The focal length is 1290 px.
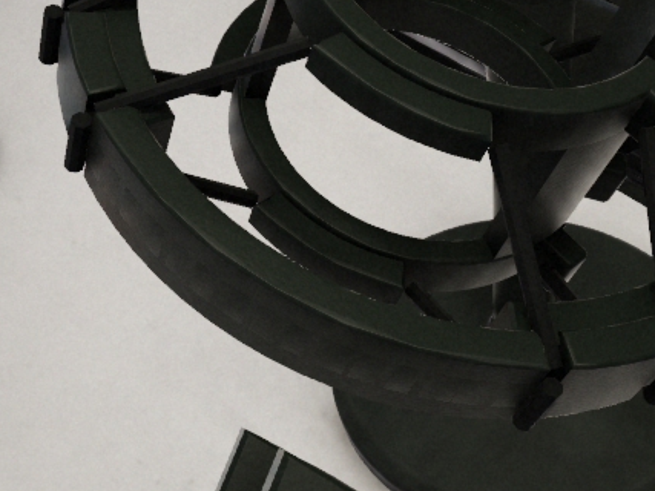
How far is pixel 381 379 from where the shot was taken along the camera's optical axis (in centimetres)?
13.5

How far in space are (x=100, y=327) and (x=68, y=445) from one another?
47 mm

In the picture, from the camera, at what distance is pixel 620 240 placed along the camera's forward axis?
414mm

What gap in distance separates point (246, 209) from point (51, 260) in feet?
0.231

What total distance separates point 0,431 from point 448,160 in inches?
7.18

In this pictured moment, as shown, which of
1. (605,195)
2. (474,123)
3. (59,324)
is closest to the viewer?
(474,123)

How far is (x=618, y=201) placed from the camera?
443 mm

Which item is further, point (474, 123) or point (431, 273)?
point (431, 273)

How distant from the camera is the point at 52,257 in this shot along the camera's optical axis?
0.451 meters

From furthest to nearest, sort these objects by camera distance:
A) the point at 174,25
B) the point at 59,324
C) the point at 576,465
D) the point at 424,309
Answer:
the point at 174,25 → the point at 59,324 → the point at 576,465 → the point at 424,309

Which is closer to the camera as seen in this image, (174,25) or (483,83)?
(483,83)

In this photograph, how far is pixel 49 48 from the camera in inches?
5.93

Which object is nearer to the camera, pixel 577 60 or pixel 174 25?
pixel 577 60

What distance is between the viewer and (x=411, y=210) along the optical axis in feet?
1.476

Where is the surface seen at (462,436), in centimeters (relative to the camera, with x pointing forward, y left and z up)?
(36.4, -3.8, -5.3)

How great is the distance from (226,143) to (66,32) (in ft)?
1.120

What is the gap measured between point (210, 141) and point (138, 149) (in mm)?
353

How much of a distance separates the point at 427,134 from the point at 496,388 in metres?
0.027

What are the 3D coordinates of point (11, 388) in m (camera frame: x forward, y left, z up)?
(0.411, 0.101, -0.046)

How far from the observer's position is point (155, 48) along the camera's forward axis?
0.532 meters

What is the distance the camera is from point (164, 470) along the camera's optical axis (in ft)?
1.257

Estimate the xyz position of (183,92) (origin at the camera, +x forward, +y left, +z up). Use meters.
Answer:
(0.139, 0.016, 0.016)

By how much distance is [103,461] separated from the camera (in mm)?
387
